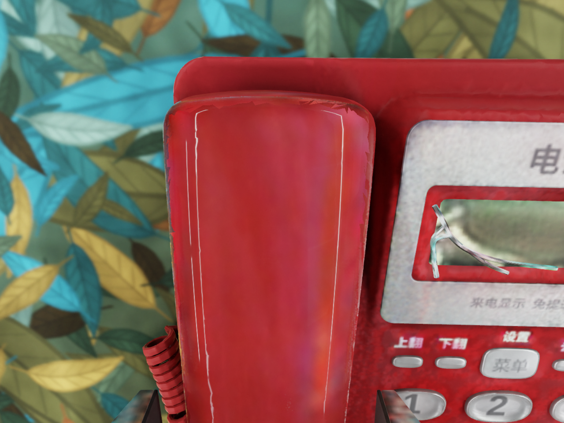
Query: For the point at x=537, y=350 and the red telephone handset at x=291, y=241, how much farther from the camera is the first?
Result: 48 mm
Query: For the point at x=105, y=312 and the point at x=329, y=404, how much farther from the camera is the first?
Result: 87 mm
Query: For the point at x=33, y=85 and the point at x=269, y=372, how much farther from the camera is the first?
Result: 68 mm
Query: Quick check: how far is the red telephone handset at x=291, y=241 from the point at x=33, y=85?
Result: 137 mm
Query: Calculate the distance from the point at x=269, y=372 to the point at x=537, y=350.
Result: 98 mm
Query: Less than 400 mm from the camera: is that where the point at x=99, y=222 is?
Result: yes
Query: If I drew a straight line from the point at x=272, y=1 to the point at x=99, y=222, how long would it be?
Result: 114 mm
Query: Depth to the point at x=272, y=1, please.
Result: 168 mm
